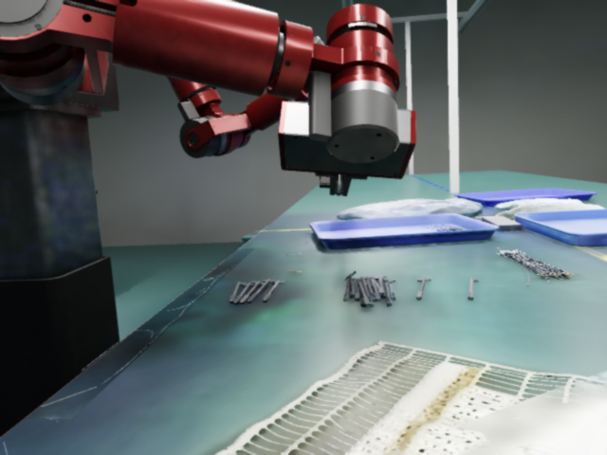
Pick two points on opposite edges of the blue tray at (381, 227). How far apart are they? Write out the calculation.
Actual size ≈ 35.6 cm
Opposite edges: (316, 236), (494, 225)
Size in pixels = sqrt((494 - 316)^2 + (236 - 225)^2) = 178 px
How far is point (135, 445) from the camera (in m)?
0.320
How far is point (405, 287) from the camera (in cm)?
65.4
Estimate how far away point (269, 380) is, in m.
0.404
